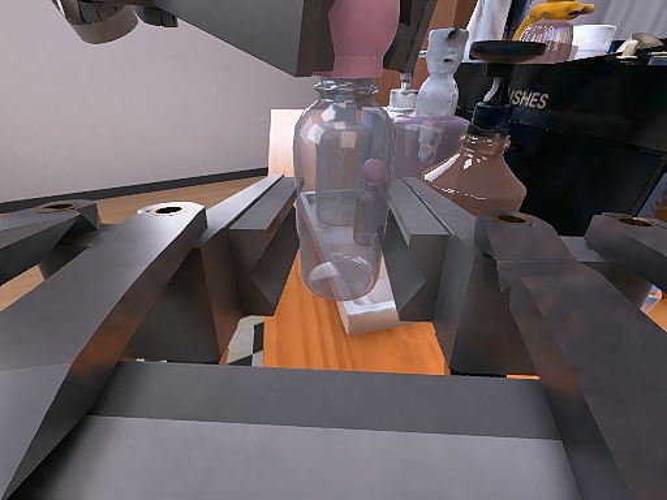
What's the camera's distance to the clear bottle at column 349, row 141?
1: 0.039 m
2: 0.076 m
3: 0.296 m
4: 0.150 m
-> 2
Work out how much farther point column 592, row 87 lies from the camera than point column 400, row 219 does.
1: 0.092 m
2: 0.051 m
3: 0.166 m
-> 3
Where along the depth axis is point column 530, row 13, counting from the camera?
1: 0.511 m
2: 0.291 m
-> 2
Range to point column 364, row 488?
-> 0.017 m
